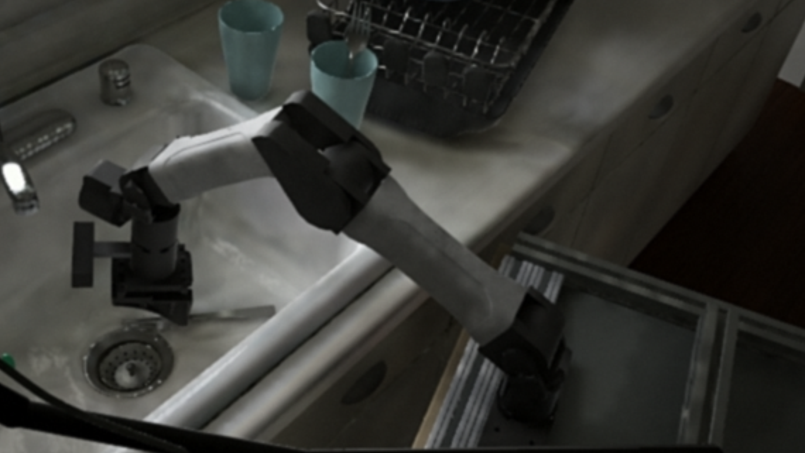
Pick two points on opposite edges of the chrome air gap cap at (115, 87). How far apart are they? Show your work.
True span ≈ 6.5 cm
Opposite edges: (115, 58), (115, 105)
Apparent span = 105 - 58 = 47 px
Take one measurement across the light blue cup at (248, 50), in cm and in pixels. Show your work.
True span ≈ 7.5 cm
Opposite edges: (223, 50), (277, 50)
Apparent span = 277 - 223 = 54 px
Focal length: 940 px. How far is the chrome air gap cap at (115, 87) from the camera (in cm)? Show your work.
Depth = focal length · true span / apparent span = 940 · 6.5 / 47 = 130.0 cm
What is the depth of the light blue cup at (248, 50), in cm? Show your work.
Depth = focal length · true span / apparent span = 940 · 7.5 / 54 = 130.6 cm
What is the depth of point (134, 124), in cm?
129.5
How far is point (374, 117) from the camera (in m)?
1.37
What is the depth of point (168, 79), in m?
1.35
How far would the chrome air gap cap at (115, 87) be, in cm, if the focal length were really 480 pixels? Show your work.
Depth = focal length · true span / apparent span = 480 · 6.5 / 47 = 66.4 cm
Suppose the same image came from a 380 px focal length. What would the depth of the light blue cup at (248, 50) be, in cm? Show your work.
Depth = focal length · true span / apparent span = 380 · 7.5 / 54 = 52.8 cm
